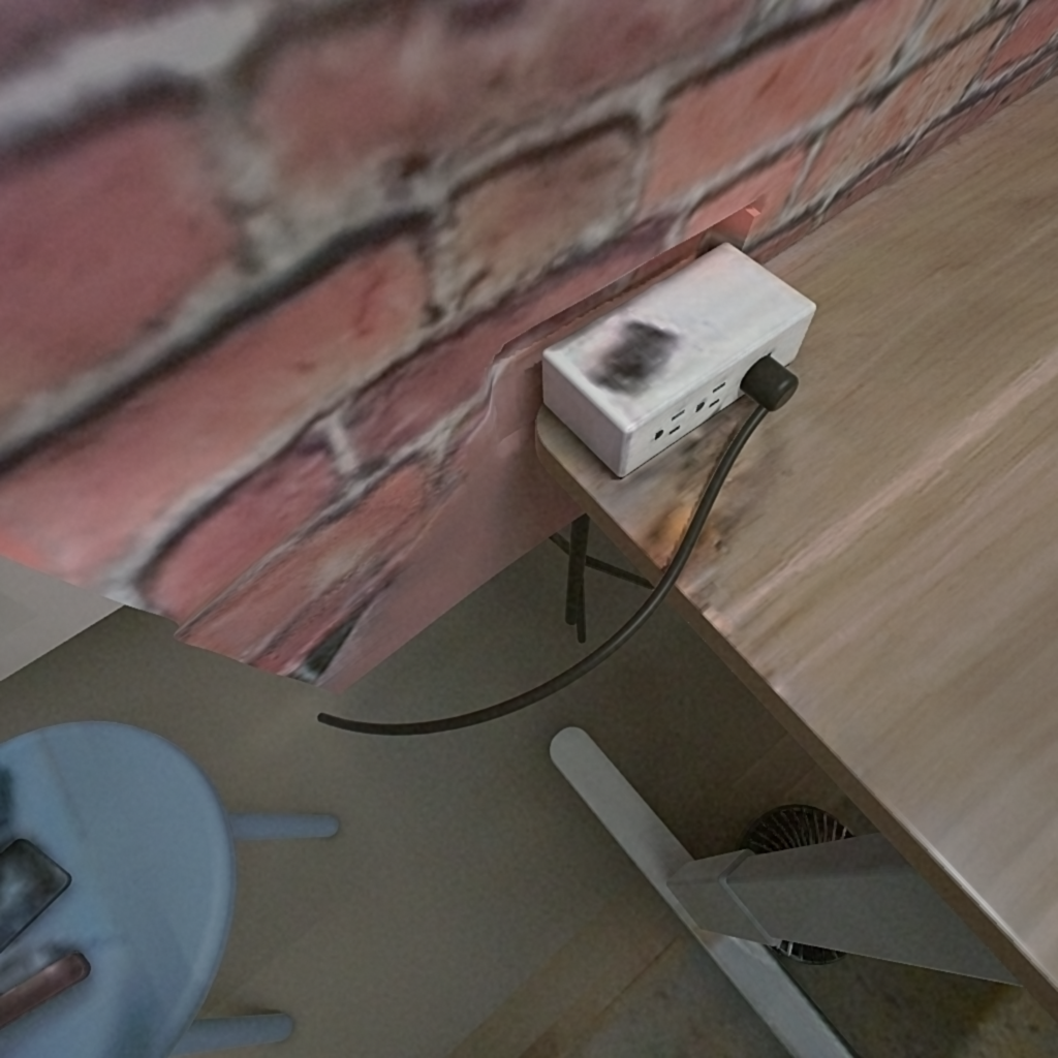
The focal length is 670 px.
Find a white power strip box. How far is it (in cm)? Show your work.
Location: (701, 353)
Edge pixels: (567, 425), (780, 279)
Apparent size = √((780 - 567)² + (425 - 279)²) = 258 px
Actual size ≈ 14.7 cm
Depth = focal length · actual size / apparent size = 670 · 14.7 / 258 = 38.2 cm
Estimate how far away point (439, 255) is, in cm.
25.3
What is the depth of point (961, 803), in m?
0.292
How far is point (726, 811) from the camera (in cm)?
109.3
